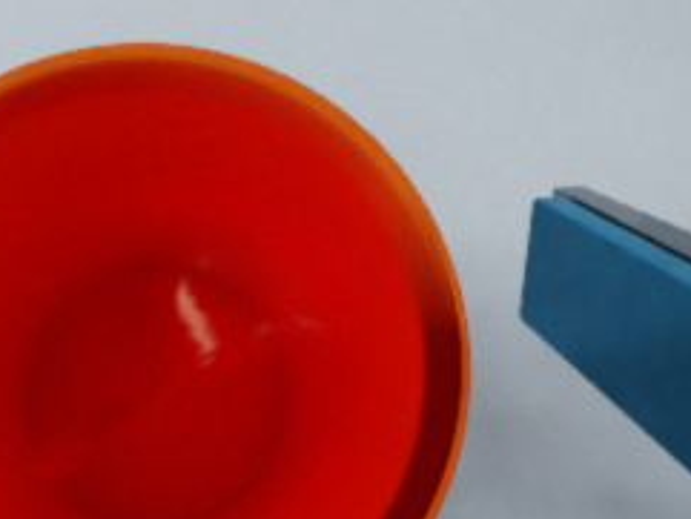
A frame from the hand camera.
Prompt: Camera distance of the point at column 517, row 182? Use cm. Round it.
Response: The point at column 517, row 182 sits 18 cm from the camera.

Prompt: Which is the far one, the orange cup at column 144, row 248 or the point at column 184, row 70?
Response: Checking the orange cup at column 144, row 248 against the point at column 184, row 70, the farther from the camera turns out to be the orange cup at column 144, row 248.

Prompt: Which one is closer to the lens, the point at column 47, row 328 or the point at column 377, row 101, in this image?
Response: Comparing the point at column 47, row 328 and the point at column 377, row 101, the smaller distance from the camera belongs to the point at column 47, row 328.

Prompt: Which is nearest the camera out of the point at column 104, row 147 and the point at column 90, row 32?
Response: In this photo, of the point at column 104, row 147 and the point at column 90, row 32, the one closer to the camera is the point at column 104, row 147.

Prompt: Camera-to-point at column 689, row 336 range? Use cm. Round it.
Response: The range from the camera to the point at column 689, row 336 is 7 cm.

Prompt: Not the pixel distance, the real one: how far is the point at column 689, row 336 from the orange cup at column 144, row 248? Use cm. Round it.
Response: The distance of the point at column 689, row 336 from the orange cup at column 144, row 248 is about 10 cm.

